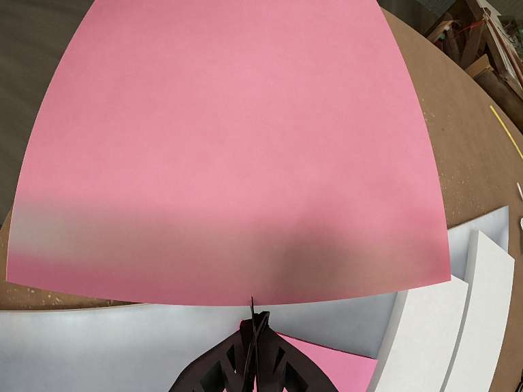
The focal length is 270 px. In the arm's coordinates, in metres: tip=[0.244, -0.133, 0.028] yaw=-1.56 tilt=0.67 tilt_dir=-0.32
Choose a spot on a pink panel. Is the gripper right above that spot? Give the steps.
Pink panel: pixel (306, 99)
Going straight down, the gripper lands at: (221, 288)
Offset right in the image ≈ 0.020 m
Offset up in the image ≈ 0.089 m
Image right, in the arm's axes = (cos(yaw), sin(yaw)) = (cos(-1.56), sin(-1.56)) = (0.011, -1.000)
Image up, in the arm's axes = (-sin(yaw), cos(yaw)) = (1.000, 0.011)
Move = offset right × image right + offset up × image up = 0.020 × (0.011, -1.000) + 0.089 × (1.000, 0.011) = (0.089, -0.019) m
Goal = tip + move = (0.244, -0.133) + (0.089, -0.019) = (0.333, -0.152) m
Distance to move = √(0.089² + (-0.019)²) = 0.091 m
Lined up (within 0.02 m)? 0.091 ≥ 0.02, so no
